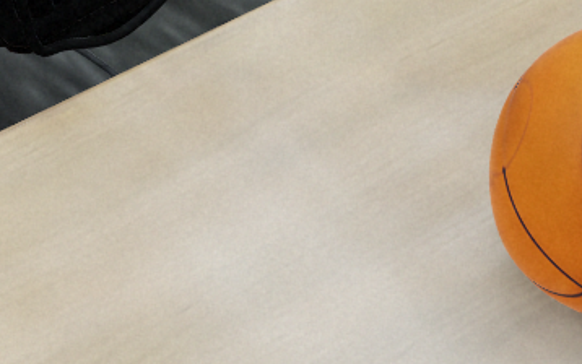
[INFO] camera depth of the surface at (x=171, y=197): 706mm
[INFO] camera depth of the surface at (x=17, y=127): 740mm
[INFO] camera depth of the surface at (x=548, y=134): 601mm
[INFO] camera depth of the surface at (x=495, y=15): 753mm
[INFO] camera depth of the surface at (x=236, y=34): 762mm
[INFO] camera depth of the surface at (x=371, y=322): 657mm
